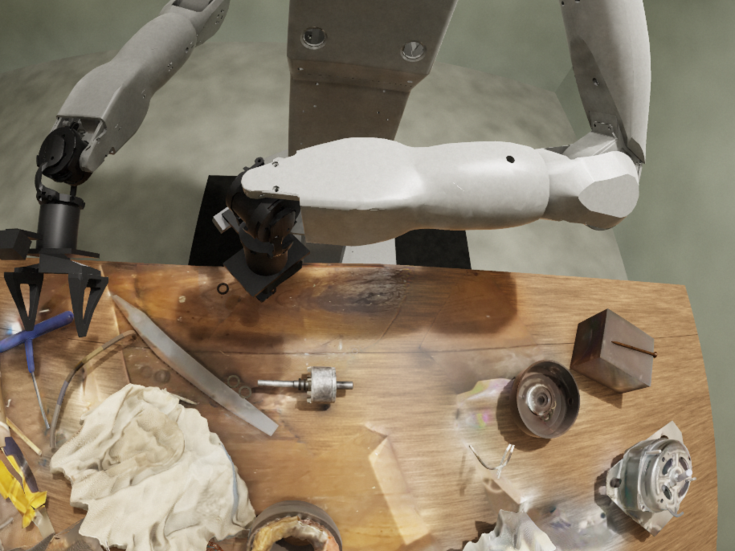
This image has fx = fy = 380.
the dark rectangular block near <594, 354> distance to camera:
0.563 m.
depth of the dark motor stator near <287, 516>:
0.386 m.
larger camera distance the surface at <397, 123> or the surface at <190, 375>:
The surface at <397, 123>.
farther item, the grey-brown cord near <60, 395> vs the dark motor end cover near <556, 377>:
The dark motor end cover.
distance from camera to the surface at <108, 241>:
1.343 m.
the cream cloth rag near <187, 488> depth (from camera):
0.387 m.
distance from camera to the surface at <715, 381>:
1.101 m.
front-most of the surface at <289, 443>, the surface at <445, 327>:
The surface at <289, 443>.
